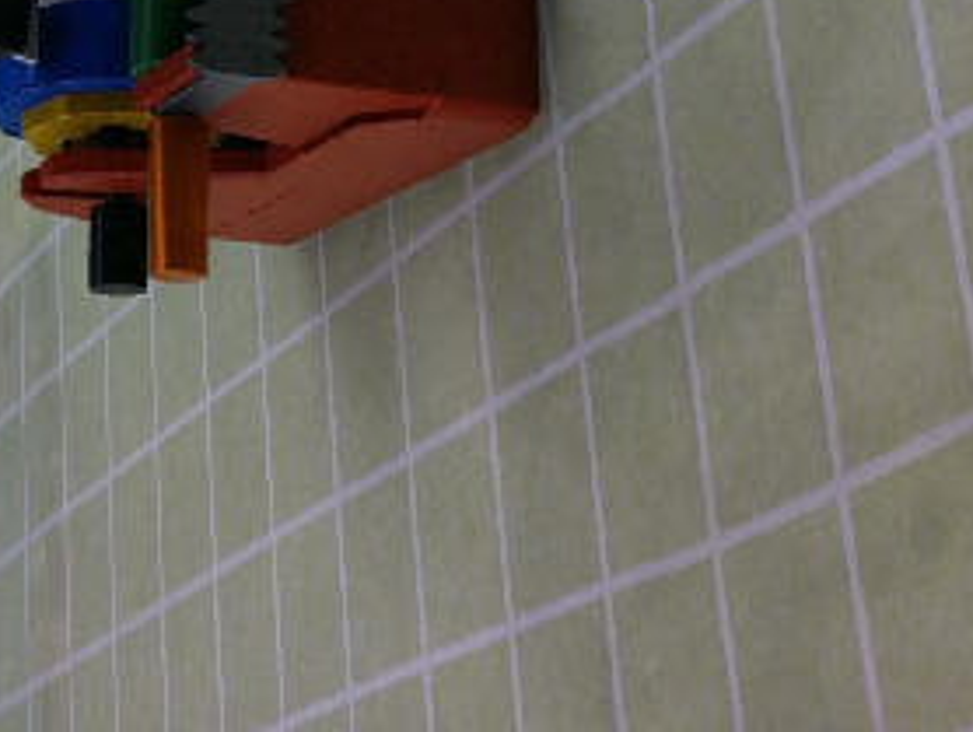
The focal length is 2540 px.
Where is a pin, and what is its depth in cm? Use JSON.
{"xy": [180, 194], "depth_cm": 53.6}
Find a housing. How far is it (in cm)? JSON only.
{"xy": [383, 82], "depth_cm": 53.3}
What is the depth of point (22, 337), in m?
0.867
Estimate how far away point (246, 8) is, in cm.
52.2
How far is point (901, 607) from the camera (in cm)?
41.5
